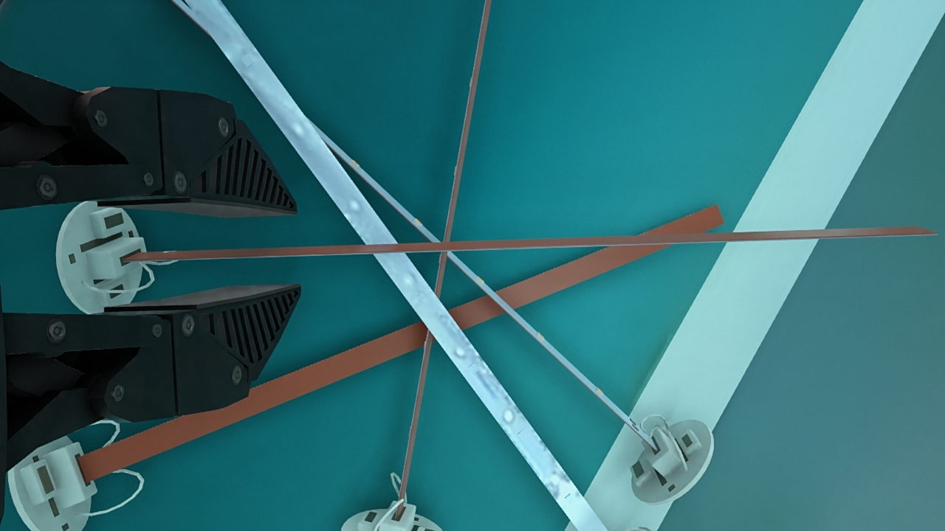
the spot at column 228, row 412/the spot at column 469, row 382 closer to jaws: The spot at column 228, row 412
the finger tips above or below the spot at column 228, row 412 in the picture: Above
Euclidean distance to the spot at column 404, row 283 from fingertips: 5.2 centimetres
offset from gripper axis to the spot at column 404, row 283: 5.0 centimetres right, 1.2 centimetres down
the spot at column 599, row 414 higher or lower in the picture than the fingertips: Lower
